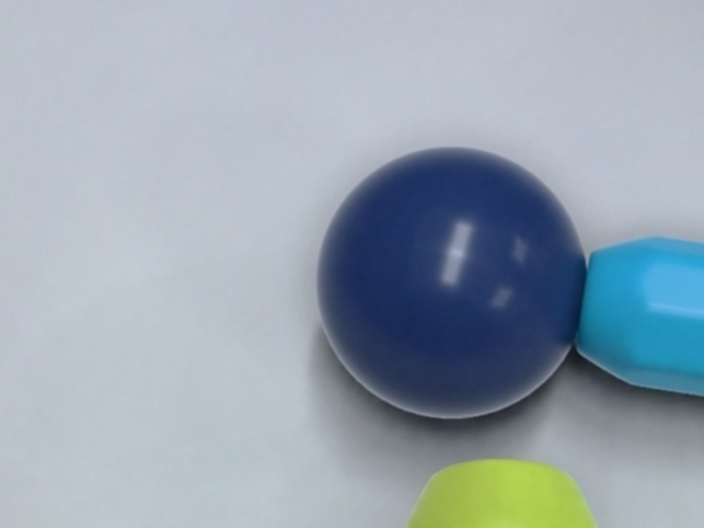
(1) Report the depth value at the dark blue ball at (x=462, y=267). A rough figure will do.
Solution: I'd estimate 17 centimetres.
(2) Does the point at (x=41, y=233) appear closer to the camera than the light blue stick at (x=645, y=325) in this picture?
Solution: no
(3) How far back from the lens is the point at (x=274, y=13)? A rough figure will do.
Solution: The depth is 23 centimetres.
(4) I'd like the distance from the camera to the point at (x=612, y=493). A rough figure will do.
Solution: 19 centimetres.
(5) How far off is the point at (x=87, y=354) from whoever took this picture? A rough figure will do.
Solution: It's roughly 20 centimetres from the lens.
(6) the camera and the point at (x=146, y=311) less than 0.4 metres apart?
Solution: yes
